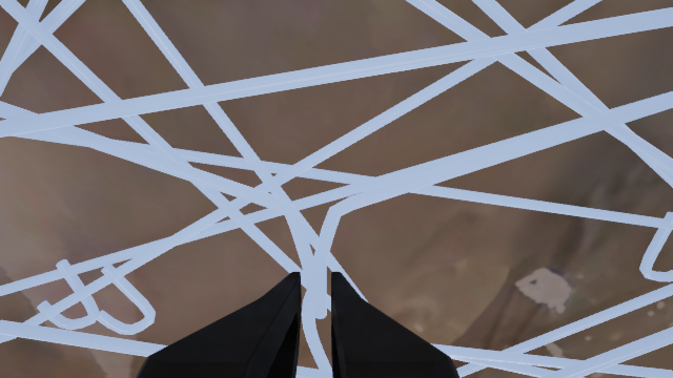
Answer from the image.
<question>From this vantage point, how far off is the blue hanger at (613, 28)?
(A) 11.4 centimetres
(B) 5.8 centimetres</question>
<answer>A</answer>
<question>Camera-to-surface at (303, 84) range?
(A) 6.3 centimetres
(B) 12.1 centimetres</question>
<answer>B</answer>
<question>How far away from the viewer does the surface at (266, 323) sit?
(A) 9.9 centimetres
(B) 46.7 centimetres
(C) 21.5 centimetres</question>
<answer>A</answer>
<question>what depth is the surface at (244, 223) at
(A) 8.3 centimetres
(B) 1.9 centimetres
(C) 17.4 centimetres
(D) 4.0 centimetres</question>
<answer>C</answer>
<question>Not the pixel distance, the real one: how far is the surface at (249, 334) from the blue hanger at (613, 28)?
(A) 34.7 centimetres
(B) 19.8 centimetres
(C) 11.3 centimetres</question>
<answer>C</answer>
<question>Camera distance of the surface at (517, 363)?
(A) 4.9 centimetres
(B) 21.9 centimetres
(C) 2.3 centimetres
(D) 10.4 centimetres</question>
<answer>B</answer>
<question>Report the depth value at the surface at (257, 200).
(A) 13.9 centimetres
(B) 19.9 centimetres</question>
<answer>A</answer>
